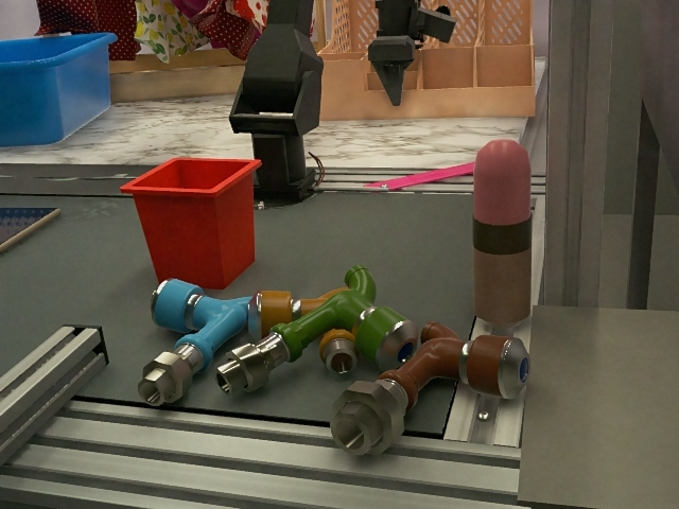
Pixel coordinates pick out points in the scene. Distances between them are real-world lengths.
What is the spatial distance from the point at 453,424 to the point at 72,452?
0.233 m

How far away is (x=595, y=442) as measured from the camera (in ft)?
1.493

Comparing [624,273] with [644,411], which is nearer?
[644,411]

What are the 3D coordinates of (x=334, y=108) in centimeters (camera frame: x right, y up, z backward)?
(-0.7, 22.0, -120.5)

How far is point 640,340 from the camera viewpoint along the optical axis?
0.554 metres

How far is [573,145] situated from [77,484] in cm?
40.1

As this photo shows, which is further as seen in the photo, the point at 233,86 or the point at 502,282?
the point at 233,86

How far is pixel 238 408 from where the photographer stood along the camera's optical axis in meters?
0.514

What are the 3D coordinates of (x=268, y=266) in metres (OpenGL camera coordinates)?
(-0.064, -0.011, -0.722)

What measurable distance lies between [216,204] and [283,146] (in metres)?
0.226

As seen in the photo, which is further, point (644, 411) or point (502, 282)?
point (502, 282)

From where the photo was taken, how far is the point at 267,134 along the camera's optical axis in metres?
0.866

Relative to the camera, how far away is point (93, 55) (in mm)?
1321

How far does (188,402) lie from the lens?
1.724 feet

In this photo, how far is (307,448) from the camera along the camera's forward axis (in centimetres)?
47.5

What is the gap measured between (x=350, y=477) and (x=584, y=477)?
0.418ft

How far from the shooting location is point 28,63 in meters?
1.132
